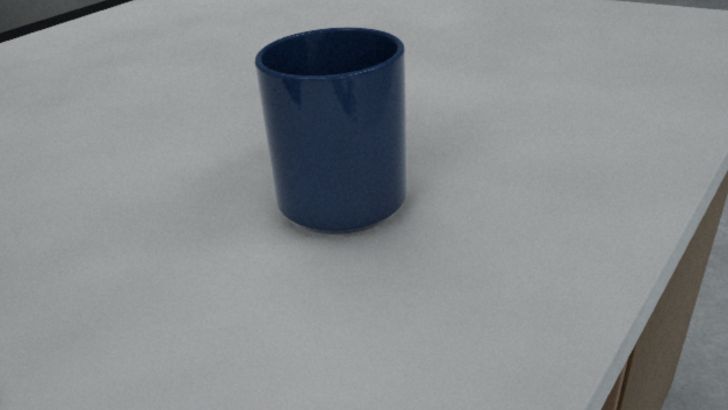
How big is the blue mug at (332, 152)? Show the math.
True size ~ 12.1 cm
Edges: (329, 28), (334, 234)
Apparent size = sqrt((334 - 329)**2 + (234 - 28)**2) = 206 px
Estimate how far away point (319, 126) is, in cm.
32.1
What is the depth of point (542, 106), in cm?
48.0
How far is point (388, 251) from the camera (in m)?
0.34
